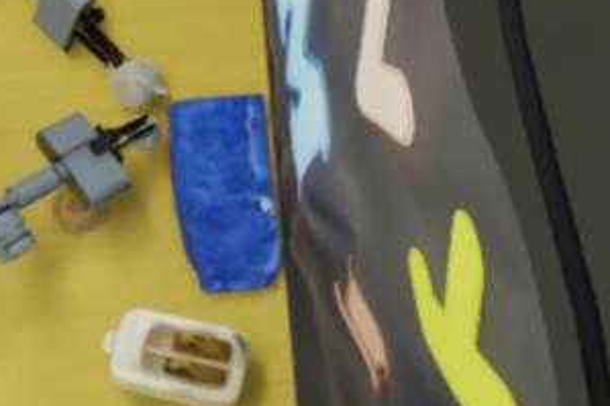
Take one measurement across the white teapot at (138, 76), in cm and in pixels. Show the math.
True size ≈ 9.4 cm
Edges: (112, 90), (158, 67)
Apparent size = √((158 - 112)² + (90 - 67)²) = 51 px
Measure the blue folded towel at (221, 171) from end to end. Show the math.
True size ≈ 36.6 cm
Edges: (213, 97), (234, 291)
Apparent size = √((234 - 213)² + (291 - 97)²) = 195 px
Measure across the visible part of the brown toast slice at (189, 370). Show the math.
True size ≈ 10.6 cm
Edges: (165, 365), (226, 378)
Apparent size = √((226 - 165)² + (378 - 365)²) = 62 px
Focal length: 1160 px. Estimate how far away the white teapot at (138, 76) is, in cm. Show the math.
Distance = focal length × true size / apparent size = 1160 × 9.4 / 51 = 213.8 cm
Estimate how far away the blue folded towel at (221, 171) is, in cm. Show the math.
Distance = focal length × true size / apparent size = 1160 × 36.6 / 195 = 217.7 cm
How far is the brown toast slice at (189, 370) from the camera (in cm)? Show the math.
Distance = focal length × true size / apparent size = 1160 × 10.6 / 62 = 198.3 cm
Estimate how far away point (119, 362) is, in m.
1.898
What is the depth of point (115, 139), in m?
1.910
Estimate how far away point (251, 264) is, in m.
2.078
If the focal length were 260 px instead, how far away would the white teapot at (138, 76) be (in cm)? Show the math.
Distance = focal length × true size / apparent size = 260 × 9.4 / 51 = 47.9 cm
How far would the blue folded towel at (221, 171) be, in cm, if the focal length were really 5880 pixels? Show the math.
Distance = focal length × true size / apparent size = 5880 × 36.6 / 195 = 1103.6 cm
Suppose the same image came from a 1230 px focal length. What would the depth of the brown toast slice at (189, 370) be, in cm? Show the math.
Distance = focal length × true size / apparent size = 1230 × 10.6 / 62 = 210.3 cm
